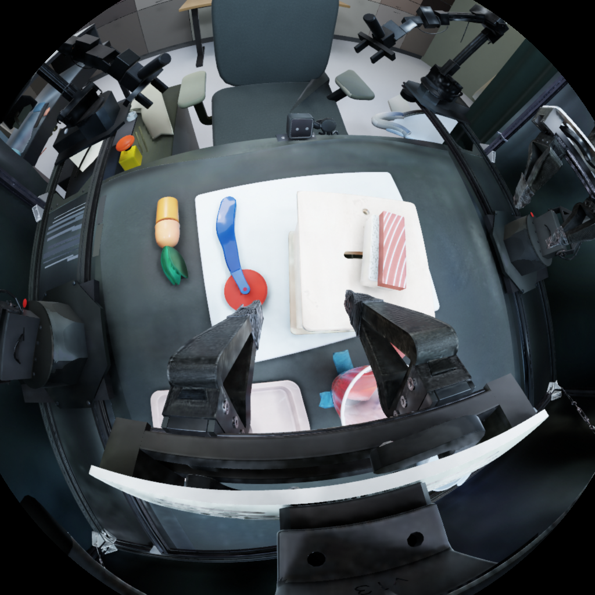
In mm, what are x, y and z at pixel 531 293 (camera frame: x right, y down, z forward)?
(626, -10, 416)

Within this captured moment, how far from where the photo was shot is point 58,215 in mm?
309

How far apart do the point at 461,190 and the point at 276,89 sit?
72.5cm

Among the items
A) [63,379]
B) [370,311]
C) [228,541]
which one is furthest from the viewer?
[228,541]

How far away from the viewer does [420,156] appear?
43.2cm

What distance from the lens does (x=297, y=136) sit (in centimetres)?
38.1

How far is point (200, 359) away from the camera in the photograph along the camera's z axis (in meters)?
0.074

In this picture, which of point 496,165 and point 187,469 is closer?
point 187,469

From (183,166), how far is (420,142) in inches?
21.19

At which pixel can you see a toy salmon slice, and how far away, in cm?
[391, 234], 20.7 cm

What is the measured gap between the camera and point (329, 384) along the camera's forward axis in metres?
0.320

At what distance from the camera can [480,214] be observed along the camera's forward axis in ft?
1.402

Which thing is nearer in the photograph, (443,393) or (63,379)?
(443,393)

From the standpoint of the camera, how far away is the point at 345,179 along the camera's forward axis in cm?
38.1

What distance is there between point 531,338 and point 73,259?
1033mm

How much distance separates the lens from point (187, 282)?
322 millimetres

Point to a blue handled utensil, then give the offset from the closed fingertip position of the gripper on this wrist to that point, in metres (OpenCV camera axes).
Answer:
(248, 285), offset (-0.068, -0.017, 0.164)

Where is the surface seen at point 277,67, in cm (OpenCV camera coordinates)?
(-7.6, -87.2, 59.9)

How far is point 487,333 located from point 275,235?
0.448 meters
